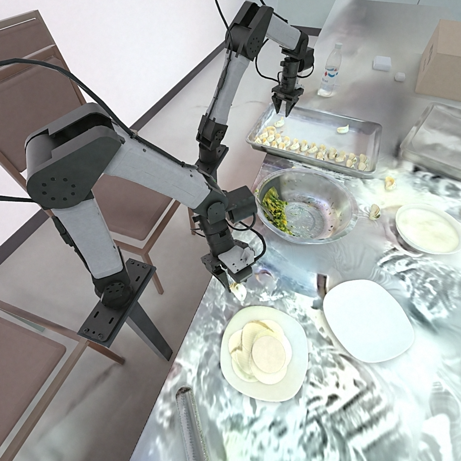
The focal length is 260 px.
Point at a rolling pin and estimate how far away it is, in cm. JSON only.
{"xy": [185, 401], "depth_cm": 48.5}
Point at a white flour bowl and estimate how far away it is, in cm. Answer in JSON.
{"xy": [446, 217], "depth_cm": 76.3}
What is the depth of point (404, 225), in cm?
74.6
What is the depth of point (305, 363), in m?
0.544
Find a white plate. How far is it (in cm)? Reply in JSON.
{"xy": [266, 390], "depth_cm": 51.8}
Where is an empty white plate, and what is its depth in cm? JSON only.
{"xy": [377, 326], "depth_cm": 60.3}
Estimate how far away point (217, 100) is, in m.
0.801
